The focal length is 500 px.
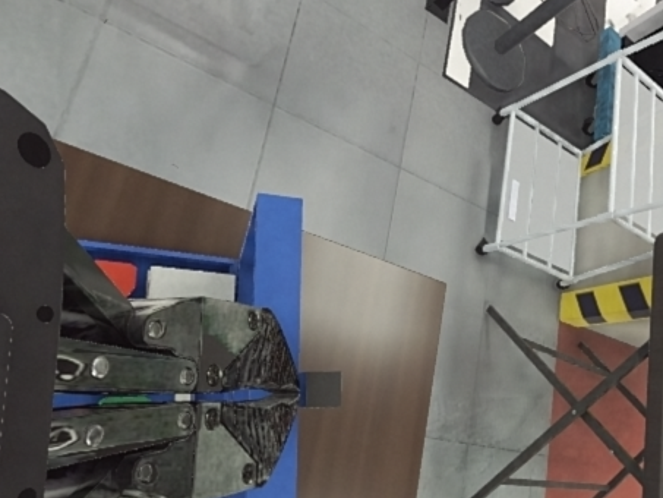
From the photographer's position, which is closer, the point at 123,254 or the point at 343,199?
the point at 123,254

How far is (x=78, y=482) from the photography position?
10.6 centimetres

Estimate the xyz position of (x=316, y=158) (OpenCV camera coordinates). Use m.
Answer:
(-0.011, -0.237, 1.464)

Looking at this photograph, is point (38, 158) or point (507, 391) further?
point (507, 391)

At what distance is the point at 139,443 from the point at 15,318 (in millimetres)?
47

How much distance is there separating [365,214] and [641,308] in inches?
36.45

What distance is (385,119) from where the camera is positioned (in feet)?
5.233

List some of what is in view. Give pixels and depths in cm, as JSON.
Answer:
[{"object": "white wheeled rack", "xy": [549, 183], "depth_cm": 171.6}, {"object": "post", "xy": [502, 47], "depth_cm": 180.1}]

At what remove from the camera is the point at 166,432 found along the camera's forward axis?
116 mm

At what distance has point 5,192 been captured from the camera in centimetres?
7.5

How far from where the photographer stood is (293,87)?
1.486 metres

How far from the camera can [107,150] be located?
1256 mm

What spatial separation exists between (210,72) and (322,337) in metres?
1.165

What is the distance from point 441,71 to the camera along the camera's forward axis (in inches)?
68.56

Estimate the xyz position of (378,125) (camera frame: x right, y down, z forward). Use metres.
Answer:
(0.170, -0.364, 1.578)

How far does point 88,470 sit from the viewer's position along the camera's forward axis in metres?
0.108

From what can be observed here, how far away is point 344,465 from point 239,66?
1257 mm

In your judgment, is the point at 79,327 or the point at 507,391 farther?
the point at 507,391
